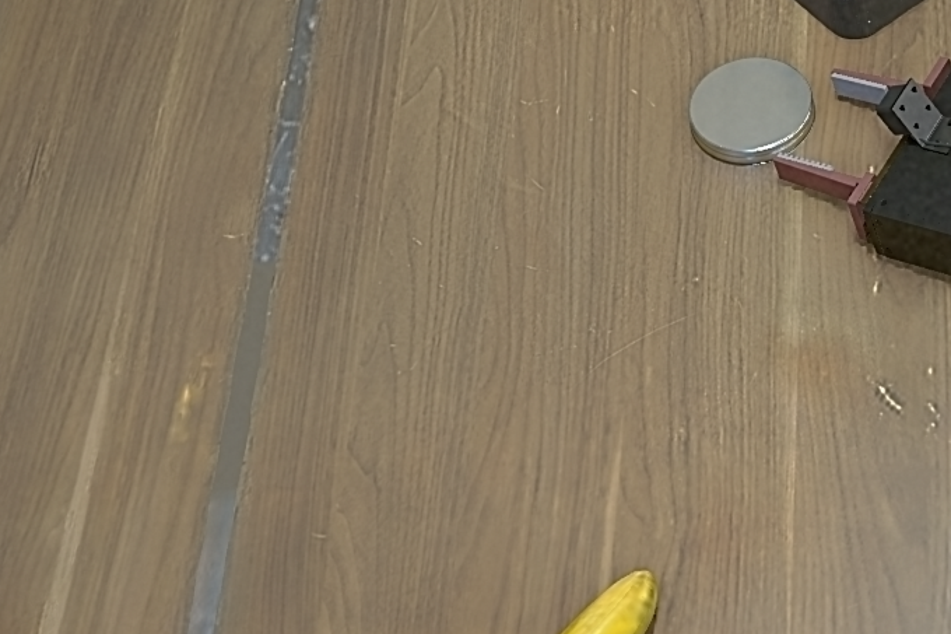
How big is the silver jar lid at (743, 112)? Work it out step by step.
Real size ≈ 8.3 cm
Edge pixels: (689, 123), (813, 99)
Apparent size = √((813 − 689)² + (123 − 99)²) = 126 px
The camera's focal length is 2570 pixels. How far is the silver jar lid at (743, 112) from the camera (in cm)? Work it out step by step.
Depth = focal length × real size / apparent size = 2570 × 8.3 / 126 = 169.3 cm
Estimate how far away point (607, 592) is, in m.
1.47
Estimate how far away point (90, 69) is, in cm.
187.3
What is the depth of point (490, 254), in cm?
168.3
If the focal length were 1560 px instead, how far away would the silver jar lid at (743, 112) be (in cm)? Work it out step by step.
Depth = focal length × real size / apparent size = 1560 × 8.3 / 126 = 102.8 cm
